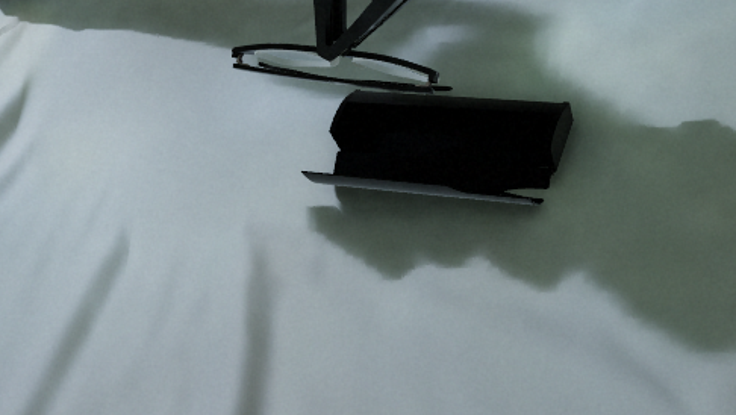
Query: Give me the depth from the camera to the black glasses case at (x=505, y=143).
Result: 83.2 centimetres
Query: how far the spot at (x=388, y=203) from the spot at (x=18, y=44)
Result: 43.3 centimetres
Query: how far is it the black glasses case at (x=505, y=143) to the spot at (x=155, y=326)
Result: 26.9 centimetres
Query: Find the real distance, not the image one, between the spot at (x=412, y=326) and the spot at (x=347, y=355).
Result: 4.4 centimetres
